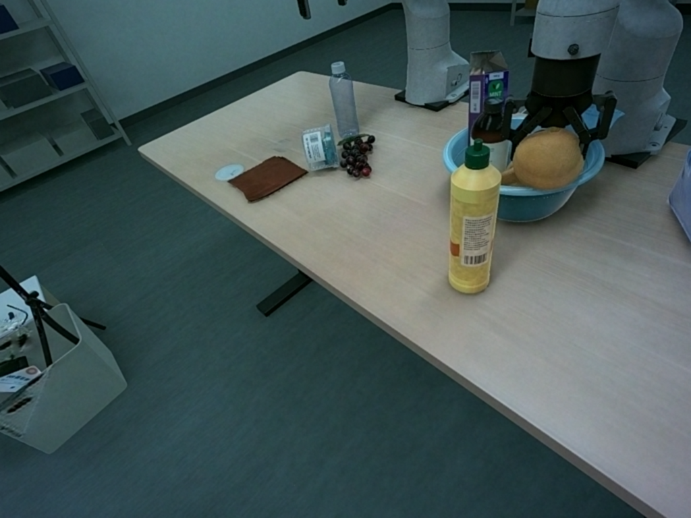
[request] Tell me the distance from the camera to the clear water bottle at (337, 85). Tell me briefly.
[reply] About 0.930 m from the camera.
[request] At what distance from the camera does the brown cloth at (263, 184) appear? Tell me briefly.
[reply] Around 0.919 m.
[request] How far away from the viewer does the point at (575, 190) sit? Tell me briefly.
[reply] Looks like 0.720 m.
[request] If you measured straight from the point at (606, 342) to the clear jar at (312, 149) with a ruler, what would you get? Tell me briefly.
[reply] Around 0.663 m.
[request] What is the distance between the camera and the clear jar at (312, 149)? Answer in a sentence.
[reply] The depth is 0.871 m.
